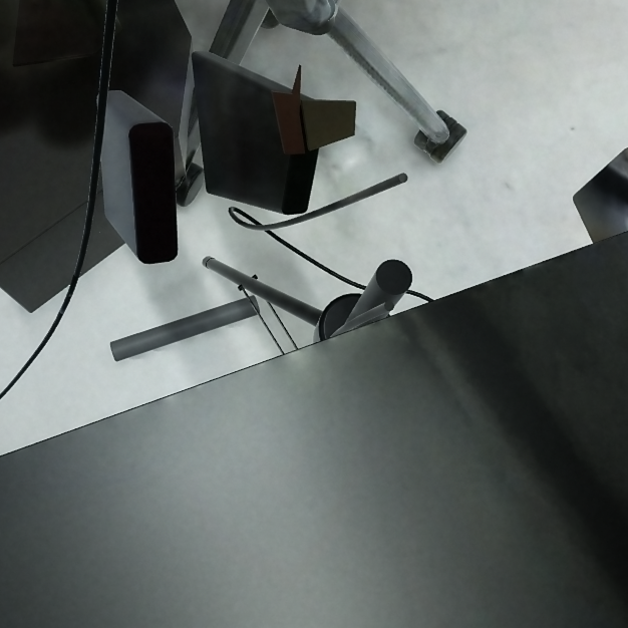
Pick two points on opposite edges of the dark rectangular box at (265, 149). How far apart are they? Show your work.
Actual size: about 11.2 cm
Edge pixels: (257, 206), (275, 81)
Apparent size = sqrt((275 - 257)^2 + (206 - 81)^2) = 126 px
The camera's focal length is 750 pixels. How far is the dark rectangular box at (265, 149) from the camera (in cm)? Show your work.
Depth = focal length * actual size / apparent size = 750 * 11.2 / 126 = 66.7 cm
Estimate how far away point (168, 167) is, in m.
0.504
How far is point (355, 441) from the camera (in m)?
0.292
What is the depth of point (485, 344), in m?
0.306
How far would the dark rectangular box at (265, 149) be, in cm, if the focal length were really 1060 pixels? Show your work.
Depth = focal length * actual size / apparent size = 1060 * 11.2 / 126 = 94.2 cm
